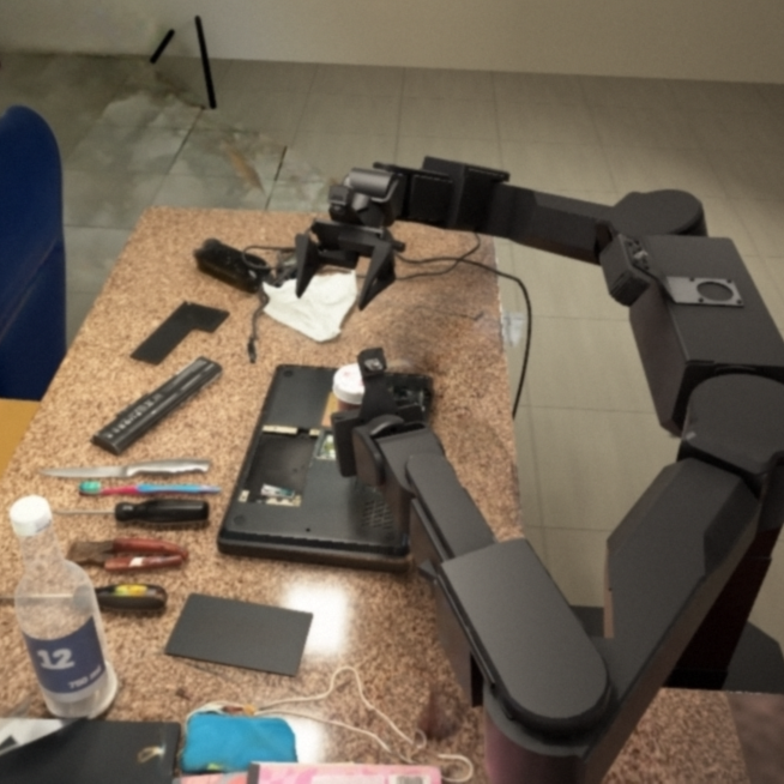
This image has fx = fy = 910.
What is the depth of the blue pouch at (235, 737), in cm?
87.8
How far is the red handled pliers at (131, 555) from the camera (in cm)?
105.3
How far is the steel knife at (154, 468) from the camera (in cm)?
116.8
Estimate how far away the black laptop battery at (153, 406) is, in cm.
135.2
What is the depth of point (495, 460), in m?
1.231
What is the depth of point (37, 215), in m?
2.280
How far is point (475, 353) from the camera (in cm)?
142.3
